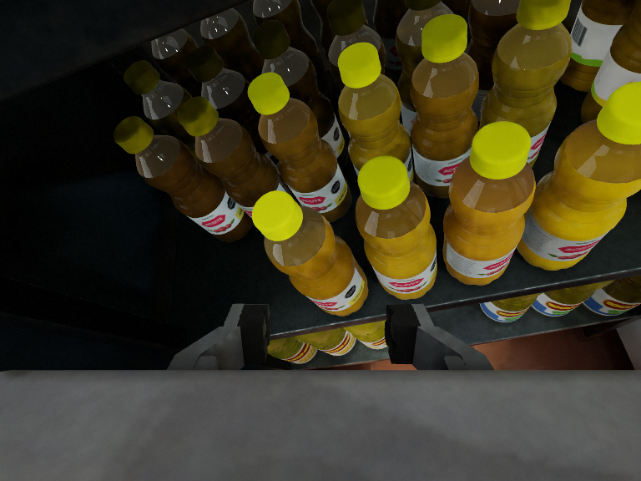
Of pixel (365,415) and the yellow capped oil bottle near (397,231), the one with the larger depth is the yellow capped oil bottle near (397,231).
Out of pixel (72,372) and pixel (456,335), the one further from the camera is pixel (456,335).
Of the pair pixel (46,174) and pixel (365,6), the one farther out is pixel (365,6).
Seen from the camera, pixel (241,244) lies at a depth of 47 cm.
